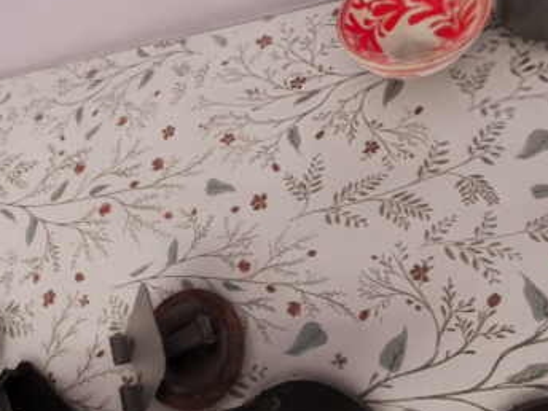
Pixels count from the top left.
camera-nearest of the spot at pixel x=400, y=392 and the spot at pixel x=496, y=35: The spot at pixel x=400, y=392.
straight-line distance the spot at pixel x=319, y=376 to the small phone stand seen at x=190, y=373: 10.0 cm.
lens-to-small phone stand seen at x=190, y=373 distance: 35.9 cm.
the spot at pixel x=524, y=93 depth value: 39.0 cm.
